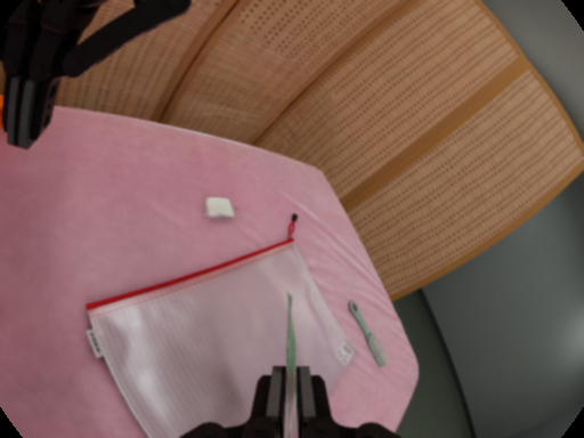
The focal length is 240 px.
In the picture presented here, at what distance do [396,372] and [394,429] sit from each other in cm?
14.0

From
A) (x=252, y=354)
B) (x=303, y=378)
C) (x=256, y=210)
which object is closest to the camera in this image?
(x=303, y=378)

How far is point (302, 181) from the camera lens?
60.6cm

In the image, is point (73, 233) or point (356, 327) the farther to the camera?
point (356, 327)

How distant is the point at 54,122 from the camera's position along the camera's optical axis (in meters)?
0.196

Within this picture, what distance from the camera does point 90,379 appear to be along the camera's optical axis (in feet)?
0.400

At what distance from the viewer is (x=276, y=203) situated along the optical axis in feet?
1.545

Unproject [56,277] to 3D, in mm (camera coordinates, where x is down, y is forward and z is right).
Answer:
(56, 144, -225)

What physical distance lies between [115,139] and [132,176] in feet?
0.242

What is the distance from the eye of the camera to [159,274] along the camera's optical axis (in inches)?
9.21

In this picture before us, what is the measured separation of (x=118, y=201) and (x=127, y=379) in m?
0.200

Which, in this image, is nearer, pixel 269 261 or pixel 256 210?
pixel 269 261

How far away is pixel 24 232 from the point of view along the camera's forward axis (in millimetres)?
131

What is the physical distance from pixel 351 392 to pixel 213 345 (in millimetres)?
258

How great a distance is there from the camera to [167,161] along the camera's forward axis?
32.7 cm

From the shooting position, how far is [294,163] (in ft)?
2.083

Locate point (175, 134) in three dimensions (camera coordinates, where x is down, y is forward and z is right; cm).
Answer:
(-15.0, 36.9, -20.6)
